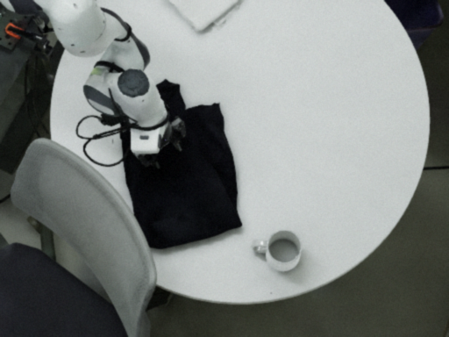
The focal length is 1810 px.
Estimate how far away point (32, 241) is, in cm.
504.3
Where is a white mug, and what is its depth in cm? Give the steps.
Position in the image: (281, 251)
Edge pixels: (267, 260), (292, 231)
Apparent span = sqrt((292 - 267)^2 + (260 - 231)^2) = 38 px
Actual span: about 9.3 cm
Depth = focal length * actual span / apparent span = 1810 * 9.3 / 38 = 443.0 cm
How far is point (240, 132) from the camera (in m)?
4.354
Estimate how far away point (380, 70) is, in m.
4.393
